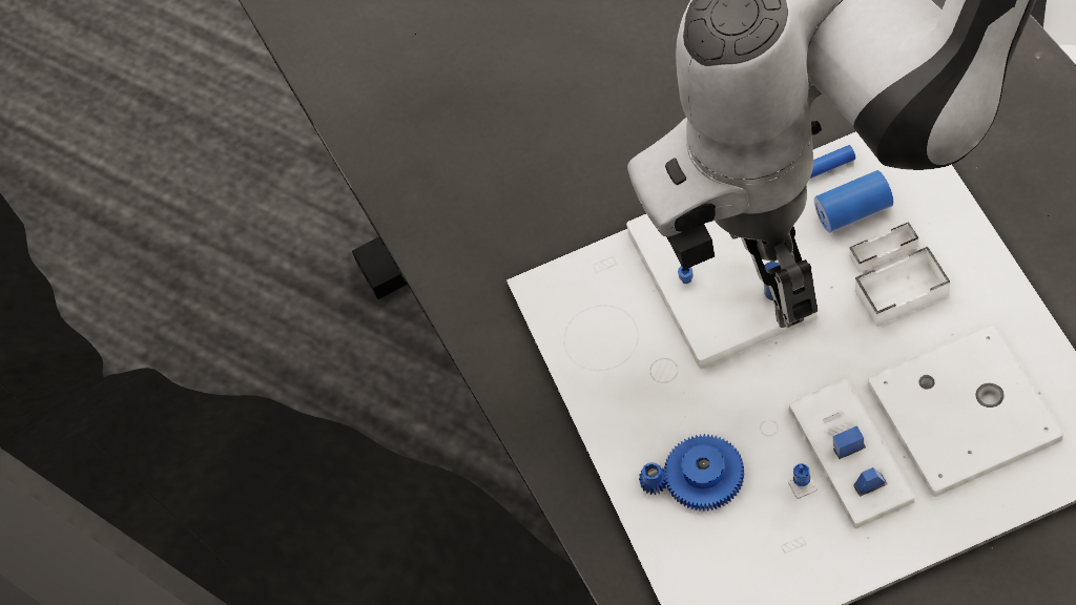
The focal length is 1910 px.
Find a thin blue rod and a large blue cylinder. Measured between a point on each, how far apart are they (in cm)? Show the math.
Thin blue rod: at (831, 159), depth ≈ 162.3 cm
Large blue cylinder: at (862, 193), depth ≈ 157.9 cm
Offset in the image plane ≈ 3.7 cm
Depth offset = 162.3 - 157.9 = 4.4 cm
Total distance = sqrt(offset in the image plane^2 + depth offset^2) = sqrt(3.7^2 + 4.4^2) = 5.7 cm
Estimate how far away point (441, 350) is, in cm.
248.2
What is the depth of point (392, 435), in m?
2.428
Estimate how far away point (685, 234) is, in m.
1.373
